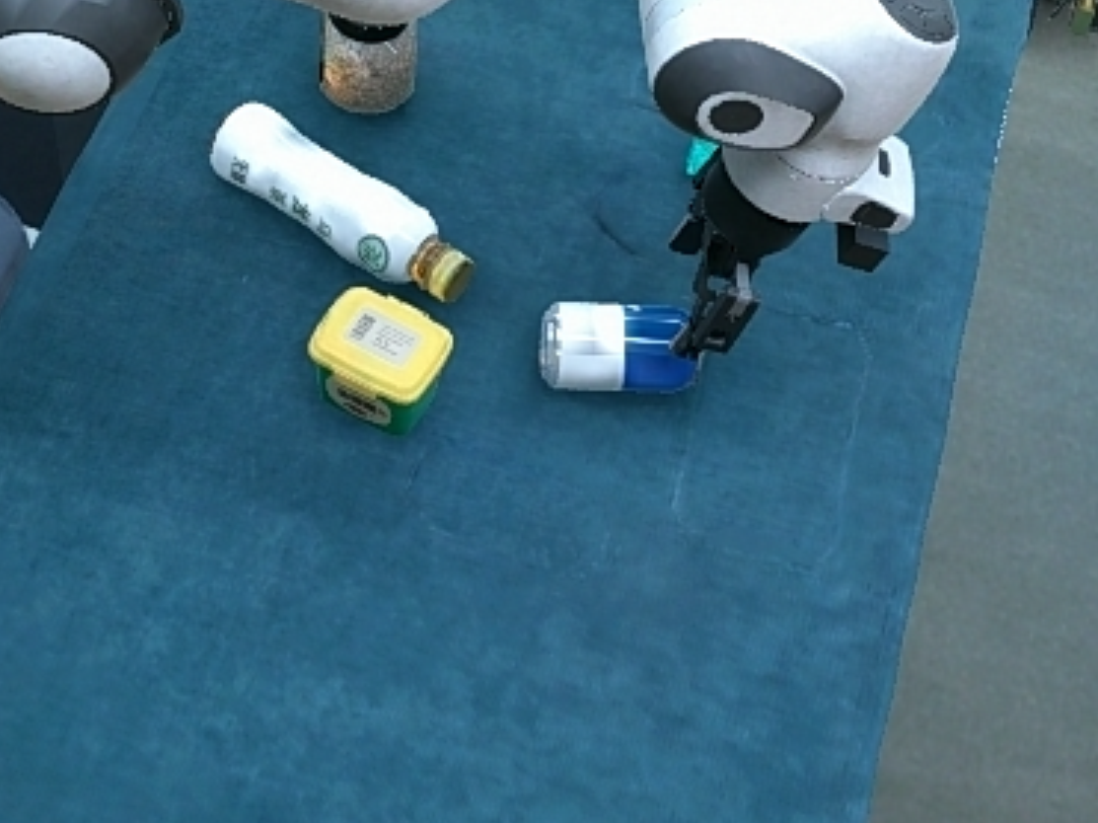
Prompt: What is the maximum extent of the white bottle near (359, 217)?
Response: roughly 0.20 m

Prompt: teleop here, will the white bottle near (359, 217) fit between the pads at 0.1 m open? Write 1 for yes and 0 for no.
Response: 1

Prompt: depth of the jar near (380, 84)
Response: roughly 1.57 m

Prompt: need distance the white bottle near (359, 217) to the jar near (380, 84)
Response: roughly 0.14 m

